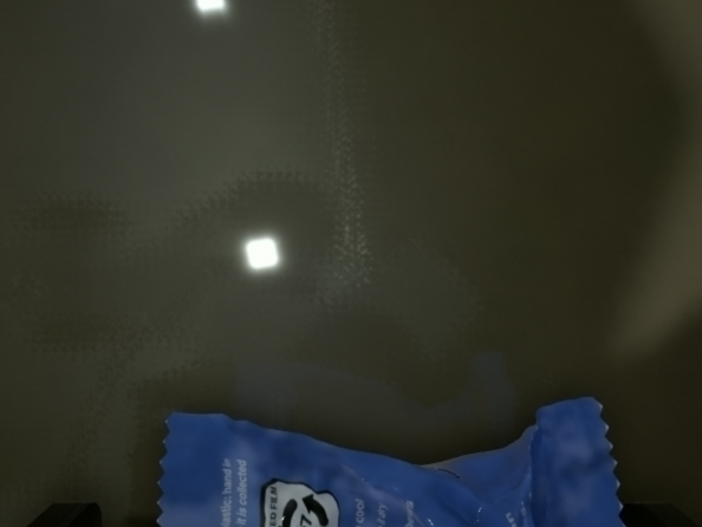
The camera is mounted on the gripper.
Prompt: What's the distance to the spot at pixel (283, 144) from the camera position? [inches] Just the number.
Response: 3.3

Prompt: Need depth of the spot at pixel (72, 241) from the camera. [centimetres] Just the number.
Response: 8.3

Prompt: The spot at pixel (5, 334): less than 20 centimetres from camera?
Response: Yes.

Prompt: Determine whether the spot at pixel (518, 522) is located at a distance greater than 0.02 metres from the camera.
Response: Yes.

